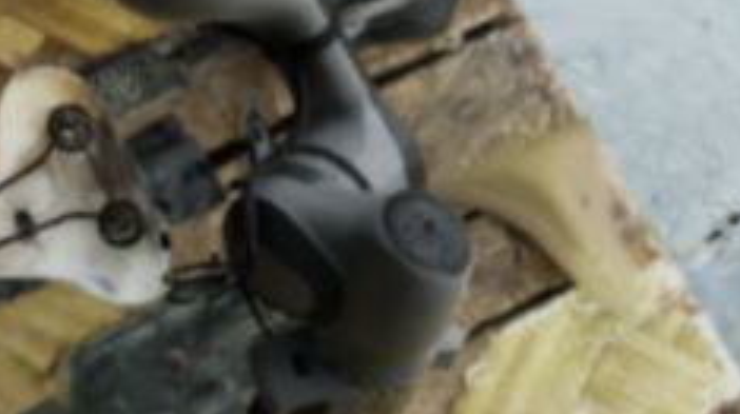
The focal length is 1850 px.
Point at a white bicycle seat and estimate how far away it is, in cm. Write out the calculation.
Location: (74, 188)
Endpoints: (18, 277), (24, 69)
Apparent size = sqrt((24 - 18)^2 + (277 - 69)^2) = 208 px
Actual size: about 18.7 cm
Distance from the camera = focal length * actual size / apparent size = 1850 * 18.7 / 208 = 166.3 cm
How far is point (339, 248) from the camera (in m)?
1.282
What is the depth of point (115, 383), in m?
1.596
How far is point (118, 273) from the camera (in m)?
1.615
